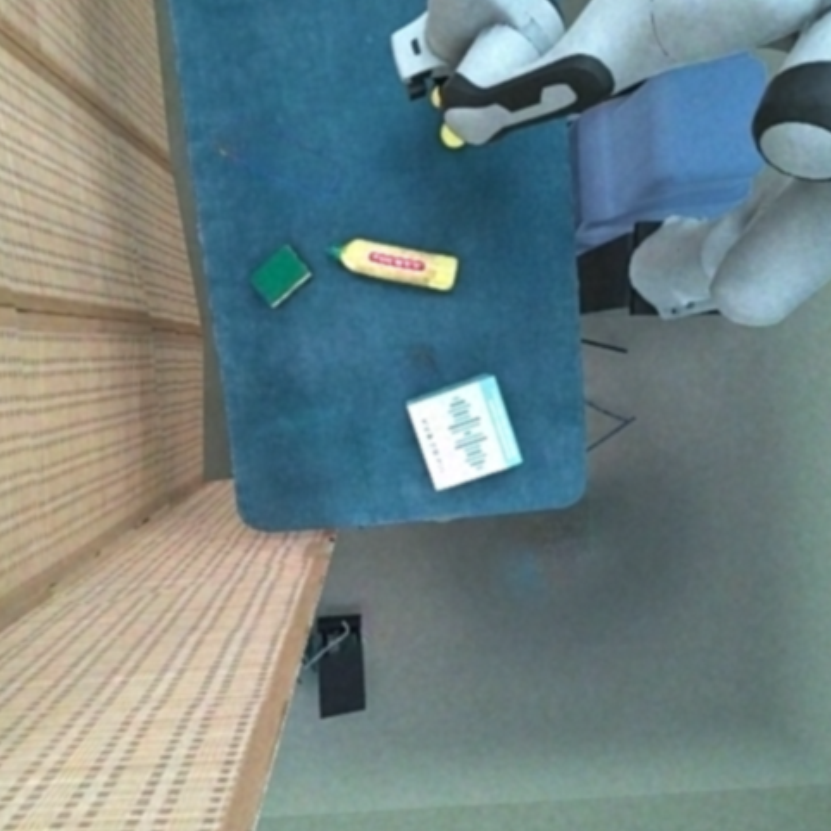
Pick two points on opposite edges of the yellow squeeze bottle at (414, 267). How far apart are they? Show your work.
Real size ≈ 21.1 cm
Edge pixels: (341, 253), (455, 275)
Apparent size = √((455 - 341)² + (275 - 253)²) = 116 px
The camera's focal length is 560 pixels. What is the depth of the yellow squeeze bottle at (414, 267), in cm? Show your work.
Distance from the camera = focal length · real size / apparent size = 560 · 21.1 / 116 = 101.9 cm
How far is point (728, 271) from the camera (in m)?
0.71
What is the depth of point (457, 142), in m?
1.02
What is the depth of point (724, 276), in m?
0.72
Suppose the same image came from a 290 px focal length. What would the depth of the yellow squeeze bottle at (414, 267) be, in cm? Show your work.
Distance from the camera = focal length · real size / apparent size = 290 · 21.1 / 116 = 52.8 cm
